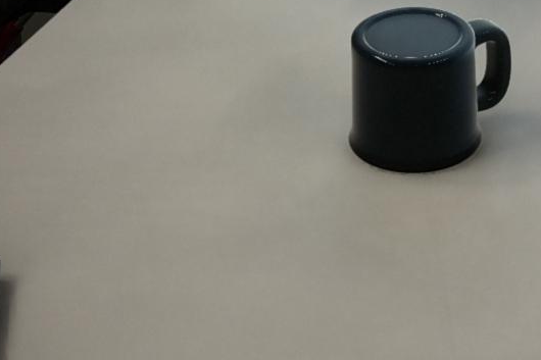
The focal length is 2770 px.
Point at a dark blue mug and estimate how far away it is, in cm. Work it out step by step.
Pixel: (425, 132)
Edges: (427, 172), (432, 8)
Span in pixels = √((432 − 427)² + (172 − 8)²) = 164 px
Actual span ≈ 13.0 cm
Depth = focal length × actual span / span in pixels = 2770 × 13.0 / 164 = 219.6 cm
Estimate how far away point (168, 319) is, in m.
1.951
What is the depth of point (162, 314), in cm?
195.7
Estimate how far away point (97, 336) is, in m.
1.936
